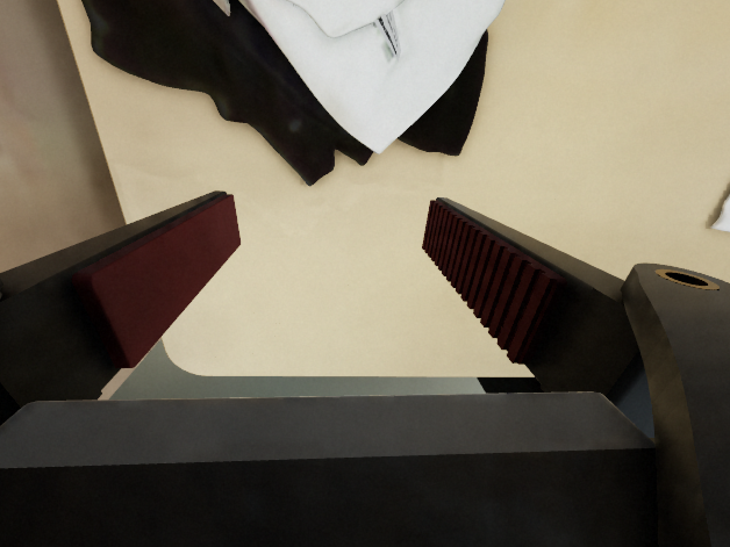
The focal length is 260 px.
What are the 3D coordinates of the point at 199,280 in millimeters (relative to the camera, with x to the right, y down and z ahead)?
(-50, 2, 75)

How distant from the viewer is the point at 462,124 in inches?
9.57

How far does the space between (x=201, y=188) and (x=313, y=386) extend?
4.545 feet

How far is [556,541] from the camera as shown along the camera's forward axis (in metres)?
0.016

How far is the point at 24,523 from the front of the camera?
0.54 inches

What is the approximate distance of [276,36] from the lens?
135 millimetres

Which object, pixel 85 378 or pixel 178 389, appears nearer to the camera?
pixel 85 378

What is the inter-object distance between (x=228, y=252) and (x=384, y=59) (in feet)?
0.500

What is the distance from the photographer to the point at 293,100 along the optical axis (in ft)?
0.662

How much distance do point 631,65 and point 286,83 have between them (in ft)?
0.993

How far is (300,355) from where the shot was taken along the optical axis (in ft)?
1.203

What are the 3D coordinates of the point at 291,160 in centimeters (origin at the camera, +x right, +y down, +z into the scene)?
(-7.3, -10.7, 24.5)

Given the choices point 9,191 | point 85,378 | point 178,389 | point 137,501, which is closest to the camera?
point 137,501

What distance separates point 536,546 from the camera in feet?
0.052

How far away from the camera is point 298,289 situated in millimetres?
318

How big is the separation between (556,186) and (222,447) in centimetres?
36.2

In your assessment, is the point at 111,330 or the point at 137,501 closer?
the point at 137,501
